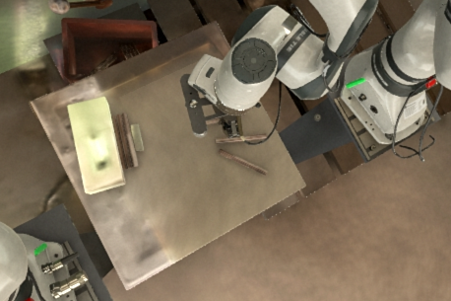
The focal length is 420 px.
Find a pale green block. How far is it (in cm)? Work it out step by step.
Position in the image: (92, 121)
Edges: (86, 100), (105, 189)
Apparent span = sqrt((105 - 86)^2 + (189 - 100)^2) = 91 px
Physical span: about 19.3 cm
Depth = focal length * physical span / apparent span = 420 * 19.3 / 91 = 89.1 cm
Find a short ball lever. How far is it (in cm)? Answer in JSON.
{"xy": [55, 2], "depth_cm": 90.2}
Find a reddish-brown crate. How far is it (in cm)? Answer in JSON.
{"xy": [90, 47], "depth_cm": 155.6}
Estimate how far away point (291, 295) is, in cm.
167.7
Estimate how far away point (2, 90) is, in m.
1.60
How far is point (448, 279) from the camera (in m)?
1.81
